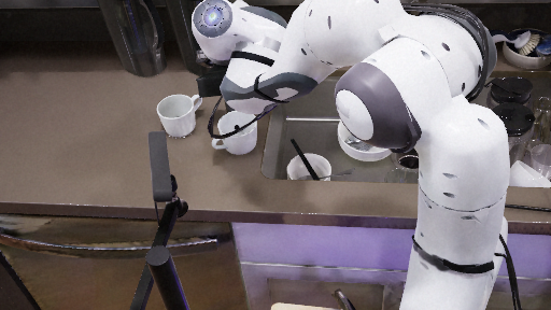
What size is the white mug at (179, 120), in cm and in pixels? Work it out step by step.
Physical span: about 10.8 cm
Endpoints: (179, 94), (179, 138)
Span in the image = 138 - 94 = 44 px
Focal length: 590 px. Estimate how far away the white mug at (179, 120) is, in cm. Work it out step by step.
Depth = focal length * physical span / span in the image = 590 * 10.8 / 44 = 144.8 cm
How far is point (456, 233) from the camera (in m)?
0.747
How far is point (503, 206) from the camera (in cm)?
74.5
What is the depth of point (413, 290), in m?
0.817
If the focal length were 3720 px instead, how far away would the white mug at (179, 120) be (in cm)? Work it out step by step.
Depth = focal length * physical span / span in the image = 3720 * 10.8 / 44 = 913.1 cm
